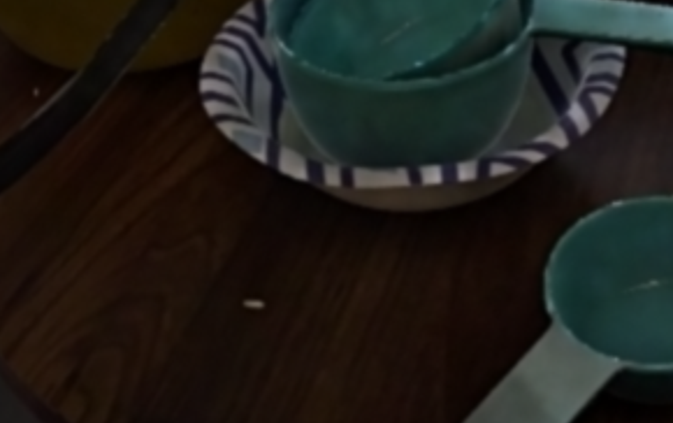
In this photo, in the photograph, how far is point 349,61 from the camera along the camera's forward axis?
0.424 m

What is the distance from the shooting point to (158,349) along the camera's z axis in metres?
0.355

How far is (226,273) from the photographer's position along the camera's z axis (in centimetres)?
37.9

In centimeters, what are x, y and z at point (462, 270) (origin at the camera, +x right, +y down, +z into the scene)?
(4.2, 2.0, 36.9)

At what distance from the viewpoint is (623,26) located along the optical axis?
369 millimetres

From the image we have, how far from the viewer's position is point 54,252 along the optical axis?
0.395 meters

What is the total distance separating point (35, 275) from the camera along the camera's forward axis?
38.7cm

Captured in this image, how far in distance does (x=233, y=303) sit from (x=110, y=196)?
0.078 meters

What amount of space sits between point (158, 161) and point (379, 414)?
153mm

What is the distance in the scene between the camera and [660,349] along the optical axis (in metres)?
0.329

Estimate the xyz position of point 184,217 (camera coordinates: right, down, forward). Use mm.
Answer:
(-55, 2, 403)

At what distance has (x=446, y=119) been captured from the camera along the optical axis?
36.3 centimetres

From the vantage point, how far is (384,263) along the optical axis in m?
0.375

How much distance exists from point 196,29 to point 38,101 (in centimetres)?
7.5

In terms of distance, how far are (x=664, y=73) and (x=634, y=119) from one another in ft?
0.108

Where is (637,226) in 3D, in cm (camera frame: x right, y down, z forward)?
(9.0, 0.5, 33.6)
